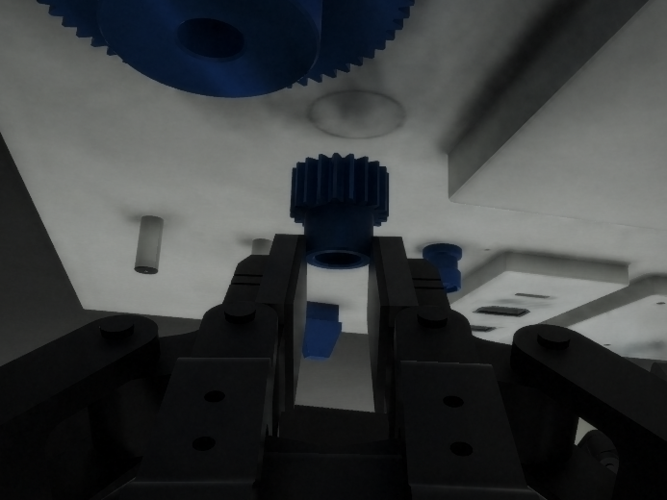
1. Next: depth of the spot at pixel (611, 264) minus depth of the small blue gear seen at (329, 214). Report lengths in cm.
11.1 cm
2. Next: depth of the spot at pixel (99, 210) minus depth of the spot at pixel (423, 170). Report lengths in cm.
4.0 cm
3. Next: depth of the spot at pixel (369, 203) minus depth of the spot at pixel (69, 358). Report lengths in cm.
5.1 cm
4. Next: depth of the spot at pixel (504, 276) minus depth of the spot at pixel (606, 95). Report lengths in cm.
12.8 cm
5. Length of the straight line joining the spot at pixel (369, 203) and the small blue gear seen at (329, 214) in cm?
0.9 cm
